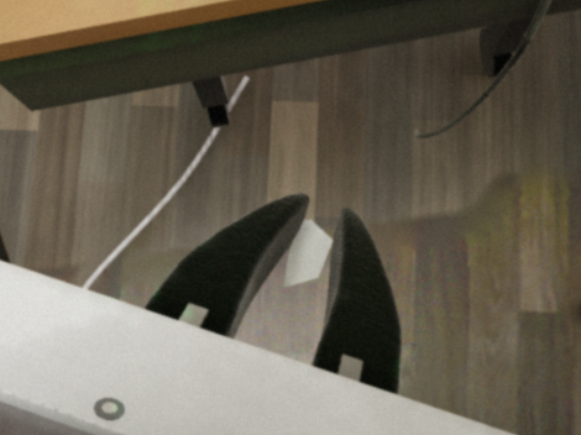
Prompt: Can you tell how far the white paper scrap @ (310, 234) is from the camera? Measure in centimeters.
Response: 27.5

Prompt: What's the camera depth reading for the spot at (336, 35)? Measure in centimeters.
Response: 40.9

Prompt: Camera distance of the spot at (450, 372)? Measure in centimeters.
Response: 109.5

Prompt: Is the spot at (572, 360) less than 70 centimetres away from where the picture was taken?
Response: no

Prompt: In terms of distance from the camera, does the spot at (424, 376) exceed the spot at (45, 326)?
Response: yes

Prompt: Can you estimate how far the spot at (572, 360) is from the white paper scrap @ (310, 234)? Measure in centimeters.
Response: 91.4

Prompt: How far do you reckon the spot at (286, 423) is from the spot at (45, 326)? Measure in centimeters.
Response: 5.1

